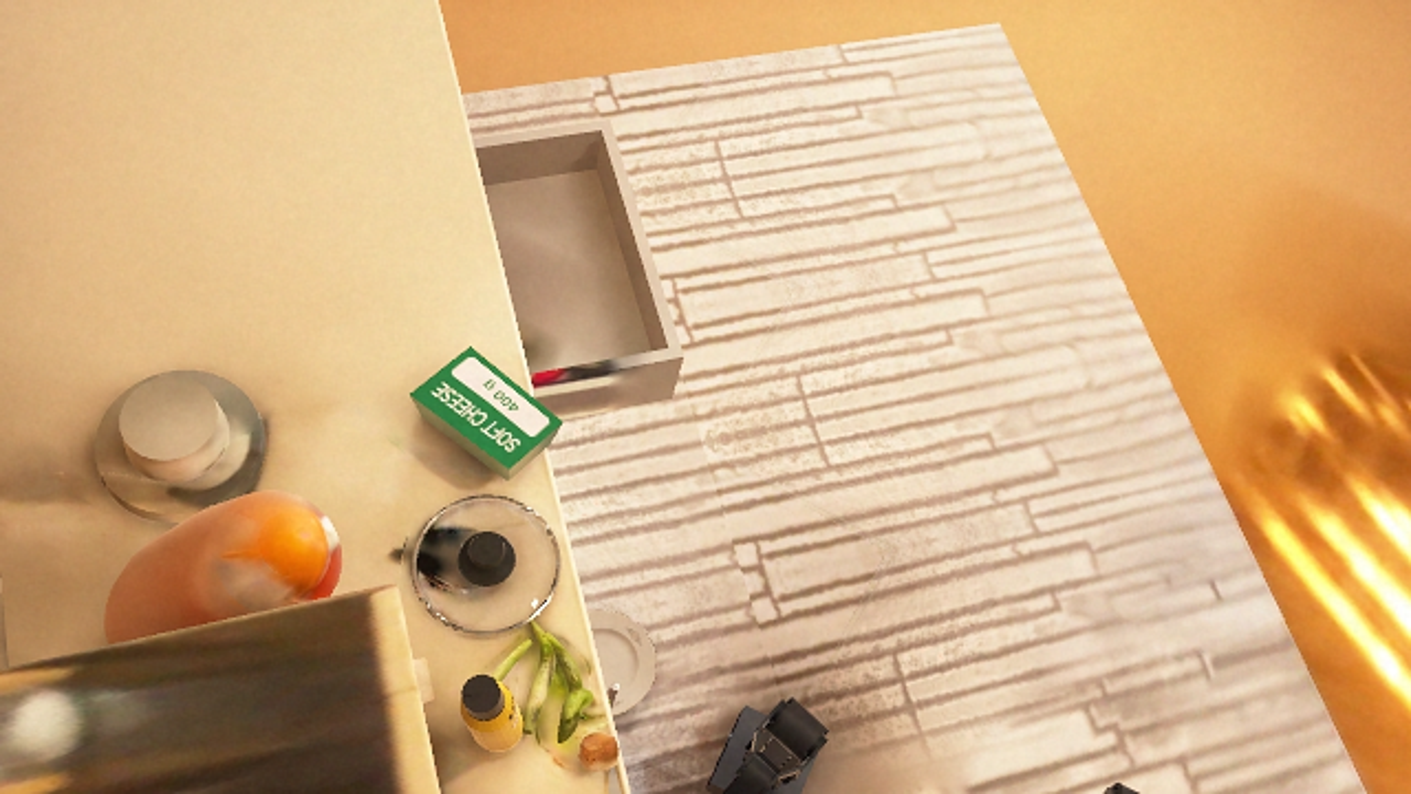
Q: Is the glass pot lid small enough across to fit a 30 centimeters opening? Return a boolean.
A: true
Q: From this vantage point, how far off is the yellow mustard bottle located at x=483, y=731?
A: approximately 137 centimeters
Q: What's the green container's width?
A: approximately 9 centimeters
